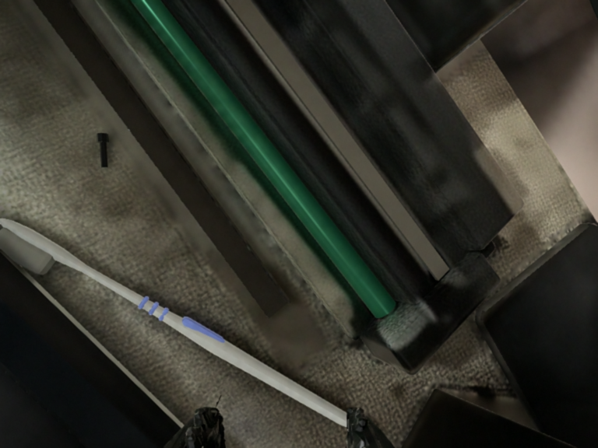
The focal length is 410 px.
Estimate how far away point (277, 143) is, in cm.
19.9
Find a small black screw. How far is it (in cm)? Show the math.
Location: (103, 155)
Edge pixels: (102, 133), (102, 167)
Span in pixels = 167 - 133 = 34 px
Physical span ~ 1.5 cm
Depth = focal length * physical span / span in pixels = 410 * 1.5 / 34 = 18.1 cm
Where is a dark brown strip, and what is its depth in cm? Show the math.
Location: (237, 260)
Edge pixels: (151, 159), (174, 142)
Span in pixels = sqrt((174 - 151)**2 + (159 - 142)**2) = 29 px
Physical span ~ 1.4 cm
Depth = focal length * physical span / span in pixels = 410 * 1.4 / 29 = 19.8 cm
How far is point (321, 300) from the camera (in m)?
0.21
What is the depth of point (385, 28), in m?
0.19
